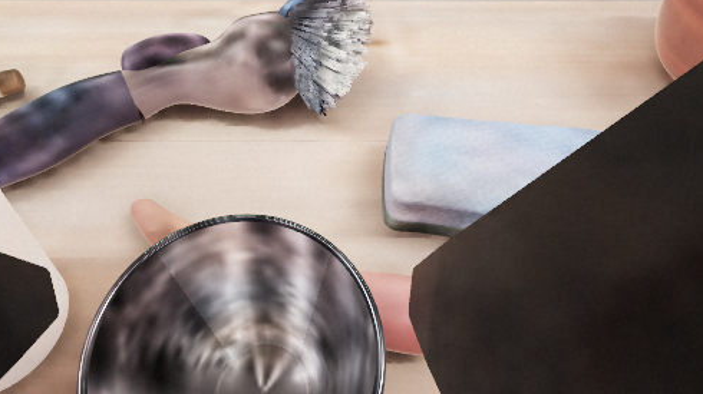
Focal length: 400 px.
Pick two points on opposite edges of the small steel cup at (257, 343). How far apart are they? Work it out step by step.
Actual size ~ 6.9 cm
Edge pixels: (83, 343), (385, 343)
Apparent size = 385 - 83 = 302 px
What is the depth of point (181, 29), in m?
0.30
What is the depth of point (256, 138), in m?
0.23
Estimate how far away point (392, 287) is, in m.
0.15
